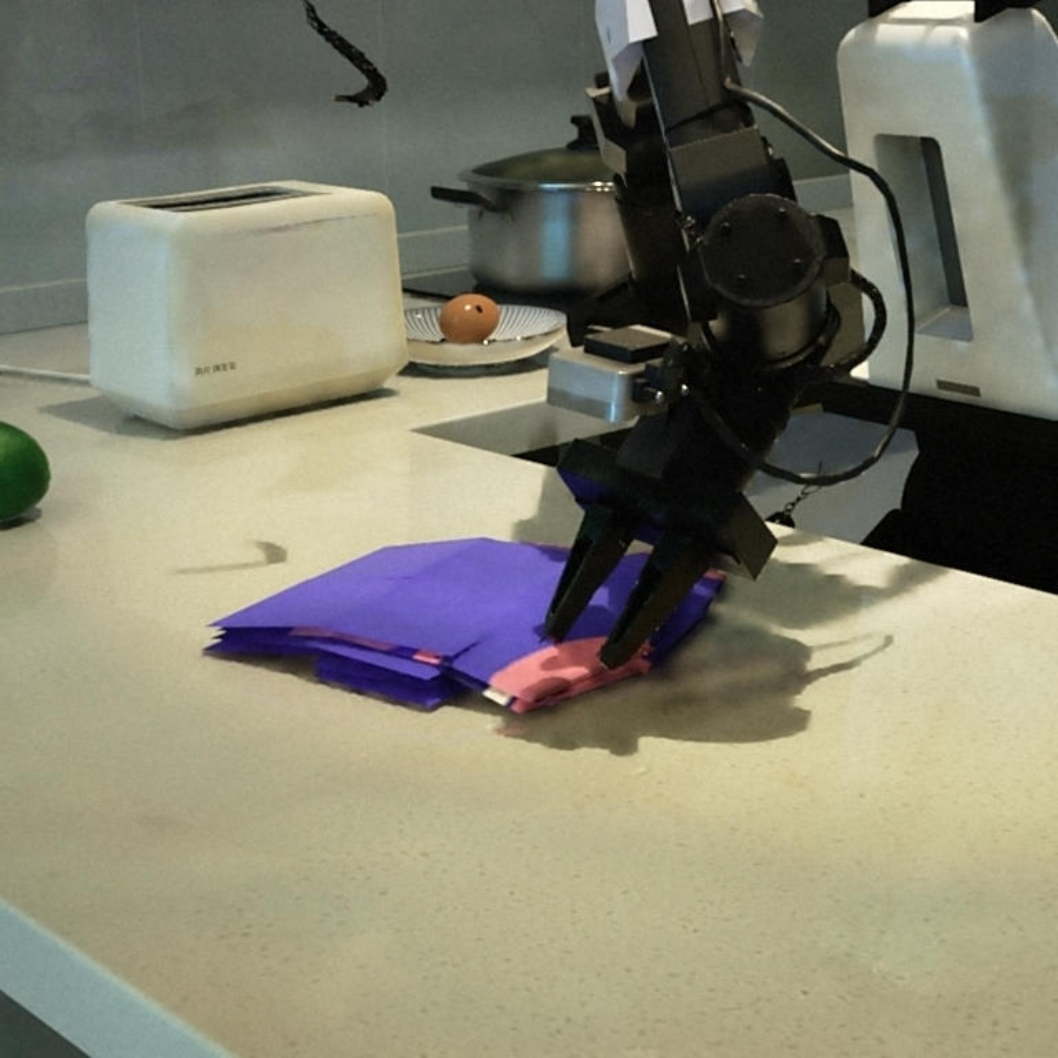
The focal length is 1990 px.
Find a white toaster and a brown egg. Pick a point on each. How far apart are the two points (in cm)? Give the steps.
White toaster: at (318, 255), depth ≈ 151.8 cm
Brown egg: at (467, 309), depth ≈ 172.1 cm
Difference across the image ≈ 10.9 cm
Depth difference = 172.1 − 151.8 = 20.3 cm
Total distance = √(difference across the image² + depth difference²) = √(10.9² + 20.3²) = 23.0 cm
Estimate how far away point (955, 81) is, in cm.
110.2
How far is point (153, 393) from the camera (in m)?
1.477
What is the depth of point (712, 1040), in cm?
64.7
